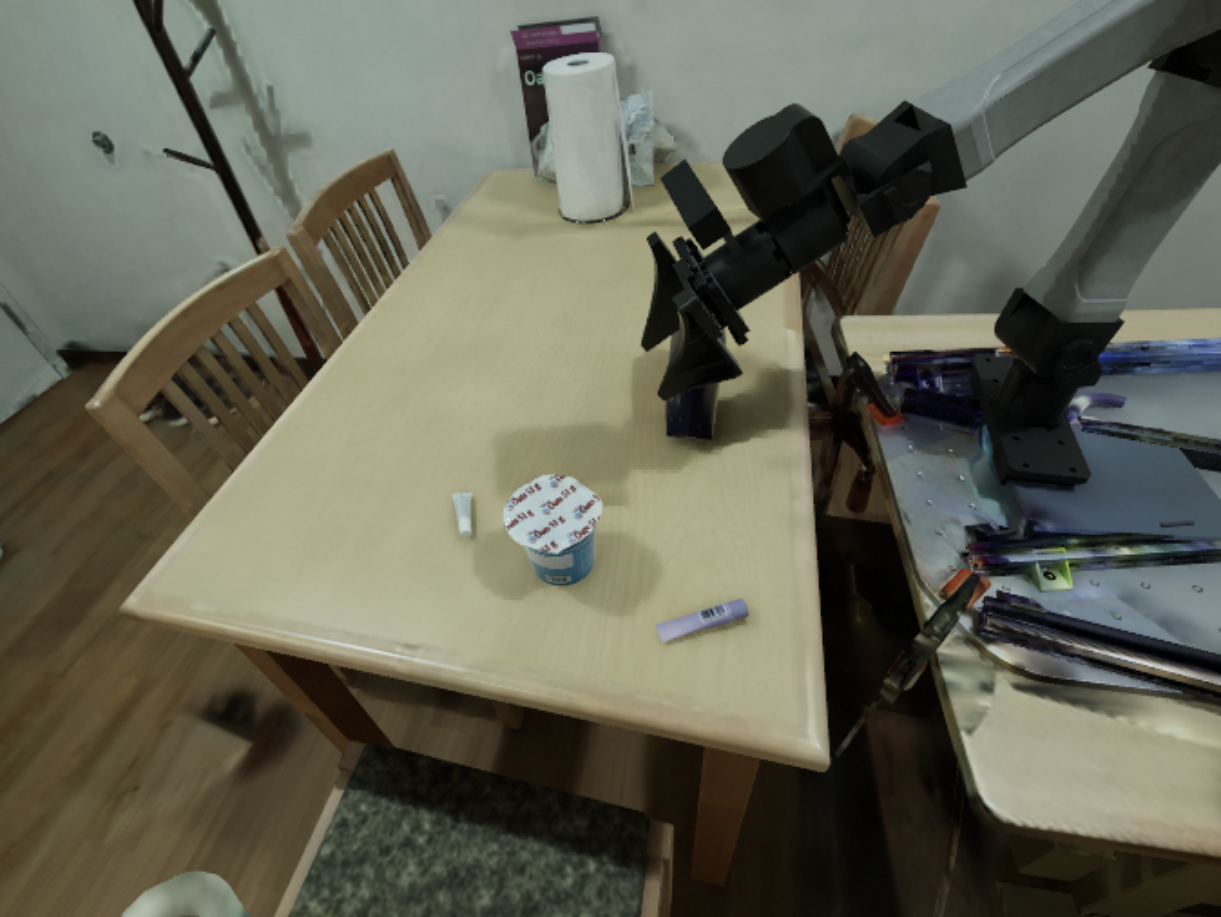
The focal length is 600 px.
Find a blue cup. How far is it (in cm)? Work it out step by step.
Position in the image: (558, 502)
Endpoints: (532, 482), (590, 571)
Size in the image = √((590 - 532)² + (571 - 482)²) = 106 px
True size ≈ 11.2 cm
Distance from the camera = focal length · true size / size in the image = 600 · 11.2 / 106 = 63.4 cm
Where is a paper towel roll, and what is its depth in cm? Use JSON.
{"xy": [595, 109], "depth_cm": 112.1}
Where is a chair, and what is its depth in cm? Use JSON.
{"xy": [116, 414], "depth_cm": 84.9}
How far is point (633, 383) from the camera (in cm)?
86.4
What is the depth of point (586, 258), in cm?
116.0
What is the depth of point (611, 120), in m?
1.151
